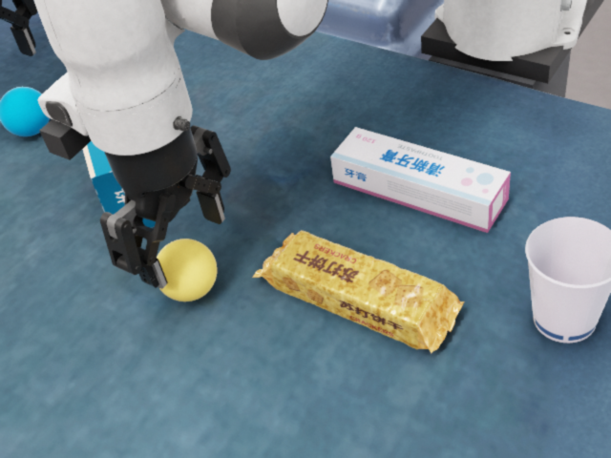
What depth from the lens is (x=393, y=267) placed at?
2.623 feet

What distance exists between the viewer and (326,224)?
35.50 inches

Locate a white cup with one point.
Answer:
(575, 268)

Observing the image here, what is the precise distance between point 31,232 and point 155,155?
0.32m

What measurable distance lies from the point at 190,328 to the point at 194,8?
1.075 ft

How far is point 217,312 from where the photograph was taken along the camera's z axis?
32.85 inches

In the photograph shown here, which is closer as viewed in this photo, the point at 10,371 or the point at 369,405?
the point at 369,405

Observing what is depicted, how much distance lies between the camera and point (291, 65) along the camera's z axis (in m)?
1.12

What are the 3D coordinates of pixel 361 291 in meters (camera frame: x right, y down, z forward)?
(0.052, 0.058, 0.784)

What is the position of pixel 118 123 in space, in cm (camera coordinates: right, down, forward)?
(-14.4, -8.1, 65.3)

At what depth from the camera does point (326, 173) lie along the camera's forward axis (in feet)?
3.15

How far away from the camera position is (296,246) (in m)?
0.83

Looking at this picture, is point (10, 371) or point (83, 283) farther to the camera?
point (83, 283)

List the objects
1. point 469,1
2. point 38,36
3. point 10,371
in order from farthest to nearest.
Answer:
point 38,36 > point 469,1 > point 10,371

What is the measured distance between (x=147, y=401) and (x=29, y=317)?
176 millimetres

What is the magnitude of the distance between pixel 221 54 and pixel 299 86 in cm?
14.0

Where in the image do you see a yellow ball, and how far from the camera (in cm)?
(194, 265), 81.0 cm

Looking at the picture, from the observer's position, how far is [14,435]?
0.76m

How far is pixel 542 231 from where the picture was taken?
0.74 meters

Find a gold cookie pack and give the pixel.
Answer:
(388,307)
